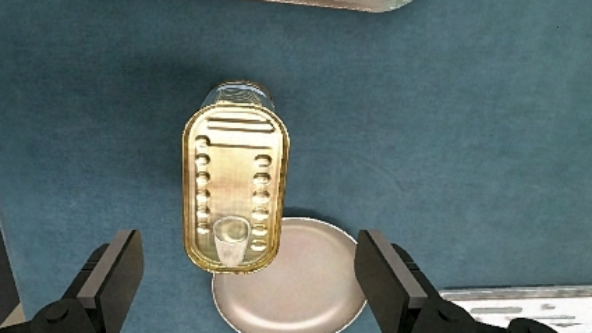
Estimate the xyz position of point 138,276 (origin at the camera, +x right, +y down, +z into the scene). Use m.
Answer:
(-0.062, 0.042, 0.118)

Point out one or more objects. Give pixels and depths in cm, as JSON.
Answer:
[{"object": "can", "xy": [236, 213], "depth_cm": 17.5}]

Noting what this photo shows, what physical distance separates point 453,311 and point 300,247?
0.206 metres

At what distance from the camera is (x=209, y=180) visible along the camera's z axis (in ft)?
0.544

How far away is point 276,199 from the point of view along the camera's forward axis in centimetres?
17.6

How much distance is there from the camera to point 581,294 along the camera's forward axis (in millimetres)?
341

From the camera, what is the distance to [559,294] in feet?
1.111

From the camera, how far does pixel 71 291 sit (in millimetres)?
89

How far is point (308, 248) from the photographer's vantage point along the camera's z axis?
0.294 meters

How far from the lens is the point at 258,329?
1.029ft

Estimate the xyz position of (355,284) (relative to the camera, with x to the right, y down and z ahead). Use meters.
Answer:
(0.048, 0.106, 0.312)

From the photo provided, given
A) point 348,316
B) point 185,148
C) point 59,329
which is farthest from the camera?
point 348,316

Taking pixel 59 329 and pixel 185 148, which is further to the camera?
pixel 185 148

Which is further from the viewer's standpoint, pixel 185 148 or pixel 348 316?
pixel 348 316

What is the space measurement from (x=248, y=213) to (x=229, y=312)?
0.168 meters

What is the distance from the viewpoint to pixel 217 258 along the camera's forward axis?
0.184m

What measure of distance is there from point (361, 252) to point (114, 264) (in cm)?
8.8

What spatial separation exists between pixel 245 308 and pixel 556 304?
275mm
